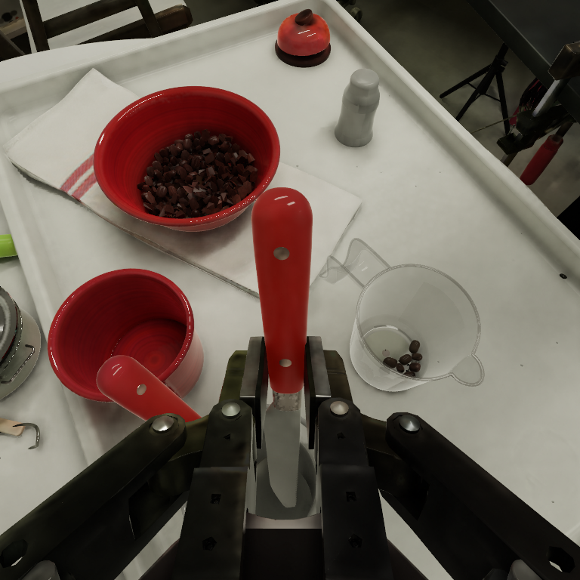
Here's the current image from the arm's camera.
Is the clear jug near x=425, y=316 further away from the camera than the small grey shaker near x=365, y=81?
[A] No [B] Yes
A
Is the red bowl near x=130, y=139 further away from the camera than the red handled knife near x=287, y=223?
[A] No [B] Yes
B
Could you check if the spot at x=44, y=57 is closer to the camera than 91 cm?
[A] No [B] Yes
B
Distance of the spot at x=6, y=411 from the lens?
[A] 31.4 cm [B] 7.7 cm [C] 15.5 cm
A
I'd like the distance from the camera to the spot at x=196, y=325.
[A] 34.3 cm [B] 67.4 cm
A
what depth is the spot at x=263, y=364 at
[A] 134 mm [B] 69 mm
A
